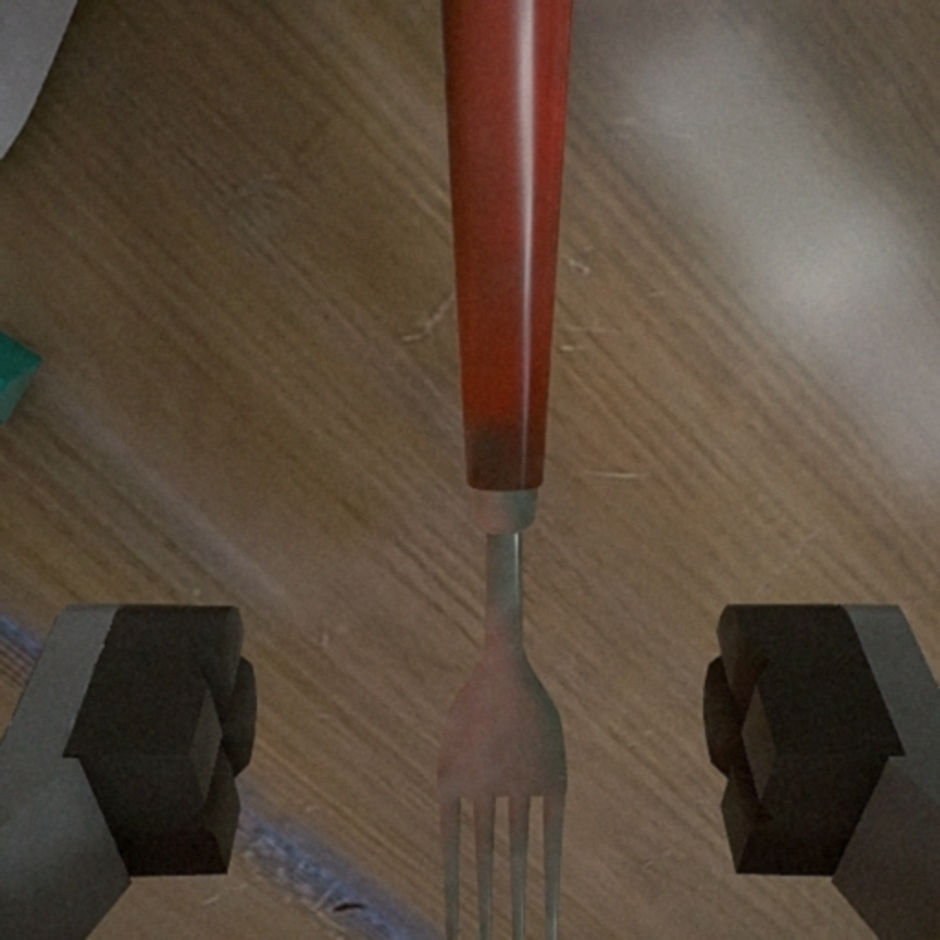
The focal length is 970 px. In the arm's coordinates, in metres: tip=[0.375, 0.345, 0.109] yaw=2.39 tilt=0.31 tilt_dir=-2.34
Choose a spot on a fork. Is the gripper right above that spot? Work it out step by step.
Fork: pixel (494, 122)
Going straight down, the gripper lands at: (475, 461)
Error right in the picture ~ 0.002 m
Error up in the picture ~ 0.044 m
Picture right, in the arm's axes = (cos(yaw), sin(yaw)) = (cos(2.39), sin(2.39)) = (-0.731, 0.683)
Picture up, in the arm's axes = (-sin(yaw), cos(yaw)) = (-0.683, -0.731)
Move = error right * picture right + error up * picture up = 0.002 * (-0.731, 0.683) + 0.044 * (-0.683, -0.731) = (-0.032, -0.031) m
Goal = tip + move = (0.375, 0.345) + (-0.032, -0.031) = (0.343, 0.314) m
Length of the move = sqrt((-0.032)**2 + (-0.031)**2) = 0.045 m
Lined up (within 0.02 m)? 0.045 >= 0.02, so no
